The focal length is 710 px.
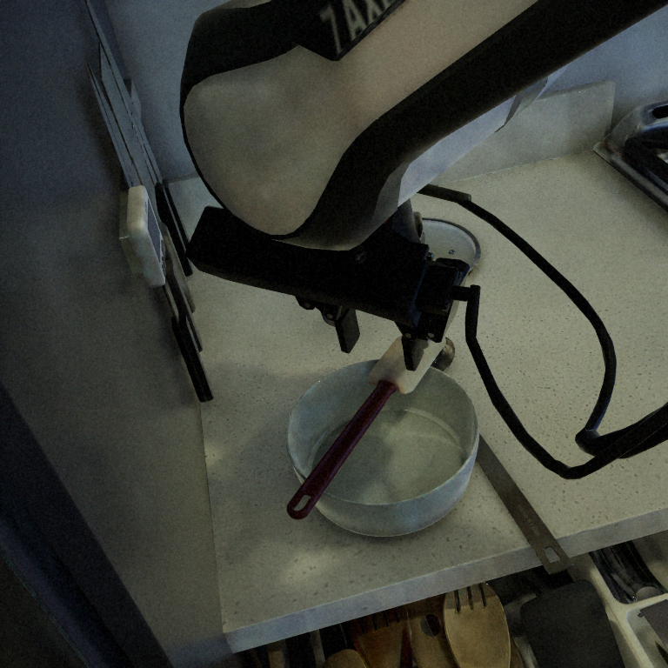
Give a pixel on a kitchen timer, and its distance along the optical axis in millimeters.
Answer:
(150, 263), 561 millimeters

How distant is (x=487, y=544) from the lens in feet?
2.016

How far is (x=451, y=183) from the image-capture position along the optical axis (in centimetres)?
110.0

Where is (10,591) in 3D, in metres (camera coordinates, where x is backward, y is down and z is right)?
(-0.276, 0.100, -0.126)

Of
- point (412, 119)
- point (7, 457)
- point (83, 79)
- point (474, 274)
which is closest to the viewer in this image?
point (412, 119)

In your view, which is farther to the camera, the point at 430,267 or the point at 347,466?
the point at 347,466

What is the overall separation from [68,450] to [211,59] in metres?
0.178

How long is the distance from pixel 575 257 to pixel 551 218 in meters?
0.097

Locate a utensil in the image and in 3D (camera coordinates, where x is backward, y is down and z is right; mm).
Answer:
(381,376), at (-680, 40, 45)

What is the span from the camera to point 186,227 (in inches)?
41.41

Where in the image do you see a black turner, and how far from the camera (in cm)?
[573,617], 65.7 cm

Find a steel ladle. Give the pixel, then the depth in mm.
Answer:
[529, 518], 625 mm

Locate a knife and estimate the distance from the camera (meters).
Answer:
(185, 344), 0.714 meters

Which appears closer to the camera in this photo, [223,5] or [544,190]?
[223,5]

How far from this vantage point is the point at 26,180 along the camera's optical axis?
0.350 meters

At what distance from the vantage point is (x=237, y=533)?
2.161ft

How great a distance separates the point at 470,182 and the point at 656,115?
0.946ft

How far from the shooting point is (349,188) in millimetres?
232

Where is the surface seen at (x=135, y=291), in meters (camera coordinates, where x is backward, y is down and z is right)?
(-0.574, -0.034, -0.161)

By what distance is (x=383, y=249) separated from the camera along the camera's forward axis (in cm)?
36.1

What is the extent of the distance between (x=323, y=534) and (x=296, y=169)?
1.553 feet

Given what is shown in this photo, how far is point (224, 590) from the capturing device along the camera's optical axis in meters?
0.616
